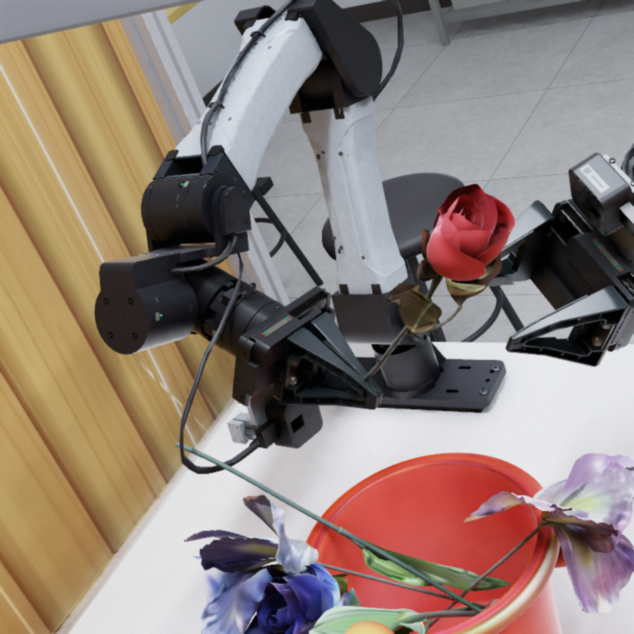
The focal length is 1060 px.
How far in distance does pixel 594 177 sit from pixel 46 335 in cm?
66.6

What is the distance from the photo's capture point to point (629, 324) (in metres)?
0.754

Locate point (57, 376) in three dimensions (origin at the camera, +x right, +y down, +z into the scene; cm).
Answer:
(-28.6, 6.5, 117.1)

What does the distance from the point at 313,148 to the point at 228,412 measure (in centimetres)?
42.4

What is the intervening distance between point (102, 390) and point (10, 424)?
13.9 centimetres

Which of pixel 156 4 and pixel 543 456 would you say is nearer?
pixel 156 4

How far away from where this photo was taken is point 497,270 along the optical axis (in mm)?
717

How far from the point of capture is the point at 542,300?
2624mm

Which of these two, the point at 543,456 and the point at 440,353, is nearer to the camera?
the point at 543,456

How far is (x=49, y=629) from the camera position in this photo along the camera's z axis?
115.8 cm

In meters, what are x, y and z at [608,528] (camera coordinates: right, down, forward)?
(0.188, 0.136, 0.685)

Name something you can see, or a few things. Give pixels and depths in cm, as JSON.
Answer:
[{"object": "red rose", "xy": [476, 226], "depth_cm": 66.6}, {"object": "blue purple iris", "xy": [226, 556], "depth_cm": 77.1}]

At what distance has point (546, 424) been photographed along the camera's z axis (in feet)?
3.568

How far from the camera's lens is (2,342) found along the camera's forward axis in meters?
1.108

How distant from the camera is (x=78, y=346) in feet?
3.930

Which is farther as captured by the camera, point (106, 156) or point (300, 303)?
point (106, 156)

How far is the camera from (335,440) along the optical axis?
3.893 feet

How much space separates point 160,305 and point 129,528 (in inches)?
20.97
